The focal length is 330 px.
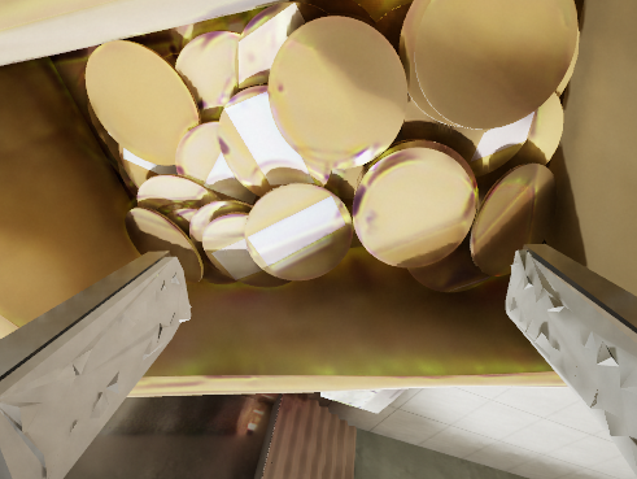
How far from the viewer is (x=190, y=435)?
1590mm

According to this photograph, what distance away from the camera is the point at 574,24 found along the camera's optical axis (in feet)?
0.366

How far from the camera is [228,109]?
0.159 metres

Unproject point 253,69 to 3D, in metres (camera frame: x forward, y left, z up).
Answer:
(0.153, 0.027, 0.074)

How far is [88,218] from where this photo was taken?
20.0 cm

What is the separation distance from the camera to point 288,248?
179 millimetres

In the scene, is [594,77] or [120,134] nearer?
[594,77]

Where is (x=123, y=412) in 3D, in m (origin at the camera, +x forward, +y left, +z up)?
(1.577, 0.868, -0.788)

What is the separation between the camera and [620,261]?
0.108 metres

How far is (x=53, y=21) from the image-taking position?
0.083m

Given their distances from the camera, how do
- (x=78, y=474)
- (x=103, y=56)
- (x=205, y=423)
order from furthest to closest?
1. (x=205, y=423)
2. (x=78, y=474)
3. (x=103, y=56)

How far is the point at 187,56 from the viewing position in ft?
0.517

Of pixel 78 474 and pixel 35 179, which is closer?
pixel 35 179

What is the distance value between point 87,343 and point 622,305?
0.073m

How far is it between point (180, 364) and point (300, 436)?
154.4cm

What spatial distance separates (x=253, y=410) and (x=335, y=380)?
1.849m

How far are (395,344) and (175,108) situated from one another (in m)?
0.155
